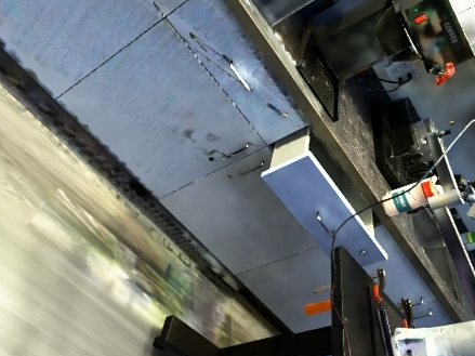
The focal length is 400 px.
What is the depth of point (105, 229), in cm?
143.6
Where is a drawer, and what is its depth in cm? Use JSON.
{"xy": [233, 74], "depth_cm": 117.9}
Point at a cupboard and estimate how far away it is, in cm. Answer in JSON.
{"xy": [152, 103], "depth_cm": 127.6}
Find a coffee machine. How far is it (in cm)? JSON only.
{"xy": [410, 11], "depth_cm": 104.9}
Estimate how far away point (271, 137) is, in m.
1.288
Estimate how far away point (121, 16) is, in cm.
112.6
